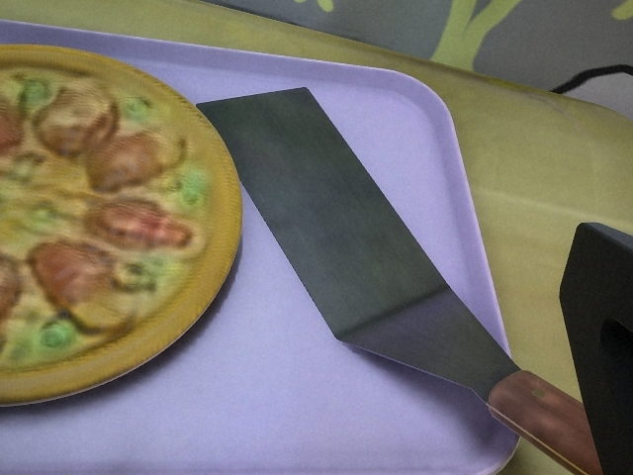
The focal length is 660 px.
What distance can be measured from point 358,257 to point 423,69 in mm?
148

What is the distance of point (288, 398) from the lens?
0.825 ft

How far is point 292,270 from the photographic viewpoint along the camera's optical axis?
0.932 ft

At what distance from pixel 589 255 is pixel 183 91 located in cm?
27.2

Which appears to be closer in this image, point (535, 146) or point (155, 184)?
point (155, 184)

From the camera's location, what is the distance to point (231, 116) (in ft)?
1.069

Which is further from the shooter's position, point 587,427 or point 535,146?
point 535,146

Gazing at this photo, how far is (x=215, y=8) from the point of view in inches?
14.76

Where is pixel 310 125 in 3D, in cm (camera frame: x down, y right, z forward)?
(-5.7, -0.3, 33.4)

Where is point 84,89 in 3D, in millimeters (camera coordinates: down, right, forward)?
(-67, -104, 296)

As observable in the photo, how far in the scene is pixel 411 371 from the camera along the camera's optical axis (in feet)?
0.884

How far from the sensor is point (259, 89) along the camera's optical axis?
342mm

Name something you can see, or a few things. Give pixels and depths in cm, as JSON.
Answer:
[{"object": "metal spatula", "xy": [394, 293], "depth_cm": 28.8}]

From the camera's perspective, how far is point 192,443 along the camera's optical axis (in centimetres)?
23.4

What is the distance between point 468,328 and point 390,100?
0.483 feet

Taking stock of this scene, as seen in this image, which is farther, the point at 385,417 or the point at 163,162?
the point at 163,162

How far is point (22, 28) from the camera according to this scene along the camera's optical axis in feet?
1.045

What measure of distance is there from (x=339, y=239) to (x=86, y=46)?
0.527 feet
